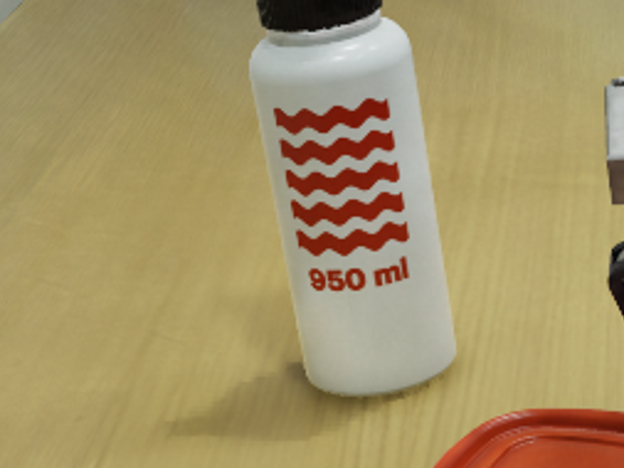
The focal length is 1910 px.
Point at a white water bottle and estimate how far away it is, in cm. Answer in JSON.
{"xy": [361, 282], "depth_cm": 106.9}
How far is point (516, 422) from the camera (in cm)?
87.1
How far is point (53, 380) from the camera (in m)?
1.197
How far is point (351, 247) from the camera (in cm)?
106.0
